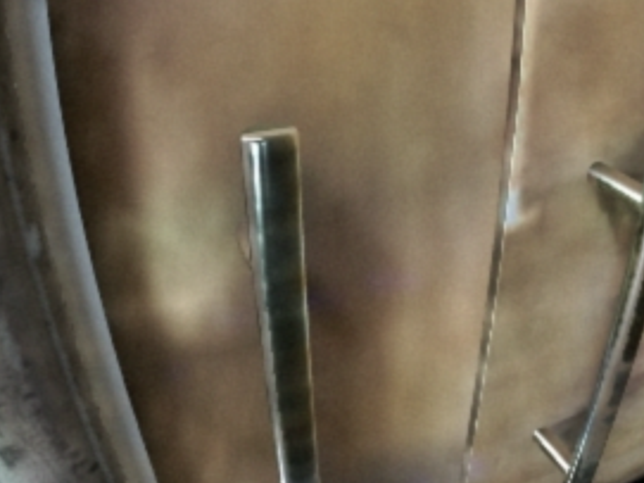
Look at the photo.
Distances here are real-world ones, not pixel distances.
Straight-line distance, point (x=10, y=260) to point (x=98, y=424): 5.2 centimeters.
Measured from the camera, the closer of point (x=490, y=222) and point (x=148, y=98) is point (x=148, y=98).
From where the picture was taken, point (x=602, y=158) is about 19.3 centimeters away.
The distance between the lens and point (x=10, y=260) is 10.7 centimeters.
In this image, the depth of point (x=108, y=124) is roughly 13.7 centimeters.
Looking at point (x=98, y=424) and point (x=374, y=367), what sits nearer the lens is point (x=98, y=424).
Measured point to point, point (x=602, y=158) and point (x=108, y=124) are 16.0 centimeters apart.
